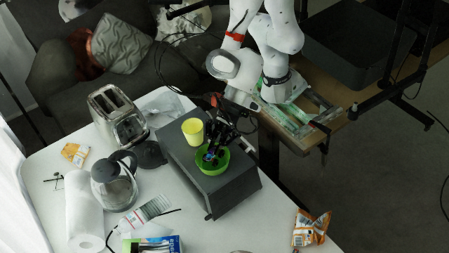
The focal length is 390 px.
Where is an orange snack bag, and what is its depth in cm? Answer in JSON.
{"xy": [302, 234], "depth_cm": 133.0}
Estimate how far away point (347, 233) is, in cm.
214.2
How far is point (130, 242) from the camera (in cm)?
130.9
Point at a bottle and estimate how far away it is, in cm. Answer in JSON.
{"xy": [162, 201], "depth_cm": 143.3}
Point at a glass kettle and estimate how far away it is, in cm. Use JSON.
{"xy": [110, 184], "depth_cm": 138.3}
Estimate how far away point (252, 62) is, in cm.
123.2
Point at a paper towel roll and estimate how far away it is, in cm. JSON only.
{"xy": [83, 211], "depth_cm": 137.8}
